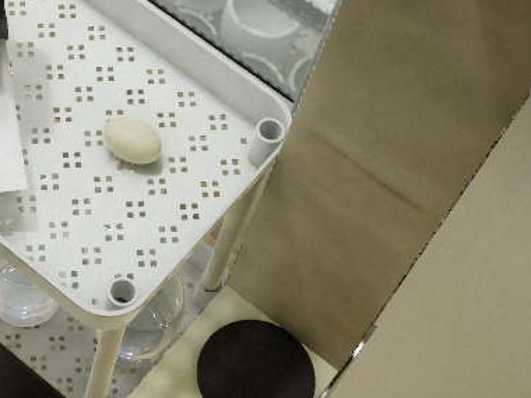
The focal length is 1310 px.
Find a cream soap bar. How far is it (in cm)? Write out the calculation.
Pixel: (127, 133)
Edges: (103, 130), (161, 150)
Span in the image = √((161 − 103)² + (150 − 130)²) = 61 px
Actual span ≈ 4.1 cm
Depth = focal length × actual span / span in the image = 1310 × 4.1 / 61 = 88.0 cm
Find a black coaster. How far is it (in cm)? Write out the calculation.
Pixel: (278, 377)
Edges: (197, 377), (315, 377)
Span in the image = 315 − 197 = 118 px
Actual span ≈ 9.1 cm
Depth = focal length × actual span / span in the image = 1310 × 9.1 / 118 = 101.0 cm
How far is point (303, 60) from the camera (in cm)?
91.2
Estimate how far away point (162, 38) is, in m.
0.92
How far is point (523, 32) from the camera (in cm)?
64.4
